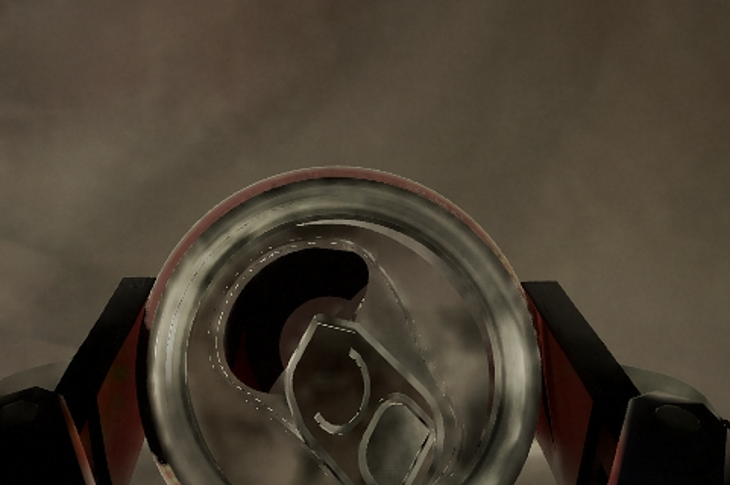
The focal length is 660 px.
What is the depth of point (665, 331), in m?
0.30
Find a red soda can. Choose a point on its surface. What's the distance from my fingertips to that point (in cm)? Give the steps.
Where the fingertips would meet: at (335, 305), depth ~ 13.4 cm
Red soda can: at (272, 413), depth ~ 9.1 cm
Forward = object depth - fingertip depth = 9.1 - 13.4 = -4.3 cm
Right of the fingertips ~ -1.0 cm
Down from the fingertips ~ 1.2 cm
Distance = sqrt(forward**2 + right**2 + down**2) = sqrt((-4.3)**2 + (-1.0)**2 + 1.2**2) = 4.6 cm
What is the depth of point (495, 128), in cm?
30.7
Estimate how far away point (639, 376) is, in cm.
9.9
